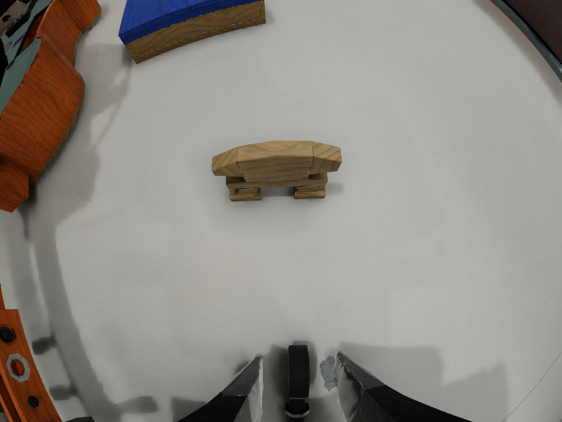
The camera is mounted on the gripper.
Q1. Tell me whether the light brown wooden block or the spot at pixel (553, 300) is closer to the end effector's fingertips.
A1. light brown wooden block

Q2. Estimate the gripper-frame move that brings the fingertips to the spot at pixel (129, 313). I need it in cm.
A2. left by 8.8; up by 0.1; forward by 2.3

Q3. Along the approach direction, how far is the spot at pixel (219, 275) past the fingertips? I need it in cm. Number only.
A3. 3.2

